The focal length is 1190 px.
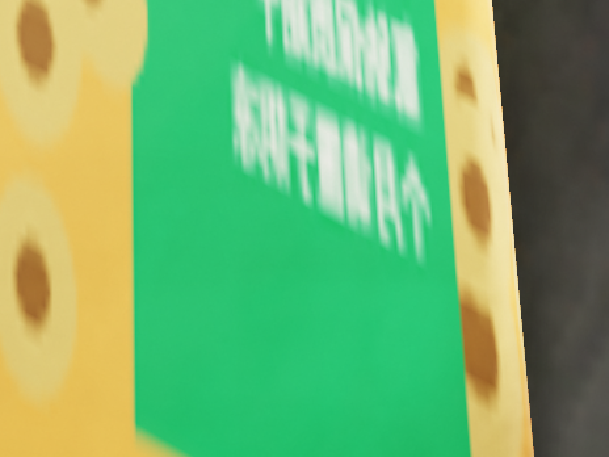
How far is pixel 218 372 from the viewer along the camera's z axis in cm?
8.9

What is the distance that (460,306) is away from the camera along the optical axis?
0.295ft

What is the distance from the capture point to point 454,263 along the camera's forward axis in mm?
90

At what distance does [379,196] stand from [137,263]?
1.9 cm

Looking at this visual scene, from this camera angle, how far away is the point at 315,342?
89mm

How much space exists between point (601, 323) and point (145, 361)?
0.062 meters

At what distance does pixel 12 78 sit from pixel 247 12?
0.019 m

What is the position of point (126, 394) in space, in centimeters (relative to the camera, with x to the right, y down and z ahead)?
(-1.3, 1.2, 8.8)

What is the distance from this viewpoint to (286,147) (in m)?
0.092

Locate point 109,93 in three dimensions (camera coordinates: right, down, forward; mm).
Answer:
(-15, -11, 92)

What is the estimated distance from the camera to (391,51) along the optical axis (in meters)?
0.093

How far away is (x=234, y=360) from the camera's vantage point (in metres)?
0.089

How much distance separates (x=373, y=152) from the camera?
9.2cm

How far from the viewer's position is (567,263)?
0.133m

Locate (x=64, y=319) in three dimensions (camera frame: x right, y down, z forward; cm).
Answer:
(-1.8, 0.7, 8.9)
